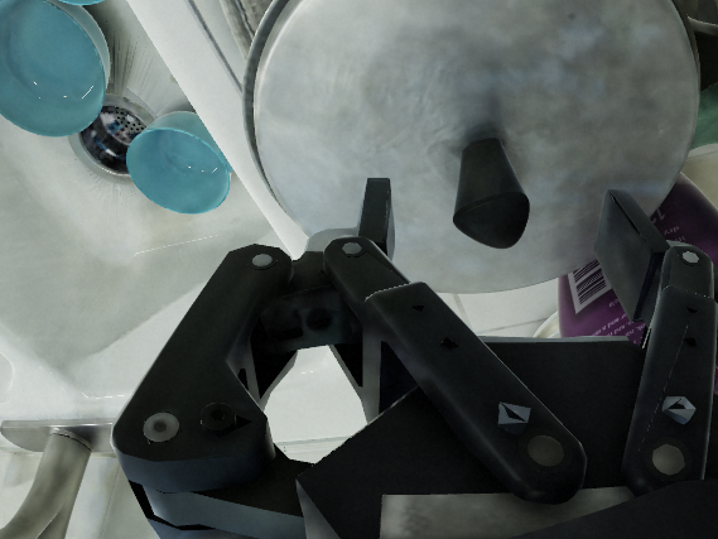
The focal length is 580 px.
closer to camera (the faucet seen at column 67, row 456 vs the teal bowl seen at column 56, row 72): The teal bowl
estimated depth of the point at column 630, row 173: 186 millimetres
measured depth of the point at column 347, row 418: 498 millimetres
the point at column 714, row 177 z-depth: 276 millimetres
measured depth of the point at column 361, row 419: 498 millimetres
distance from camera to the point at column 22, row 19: 431 millimetres
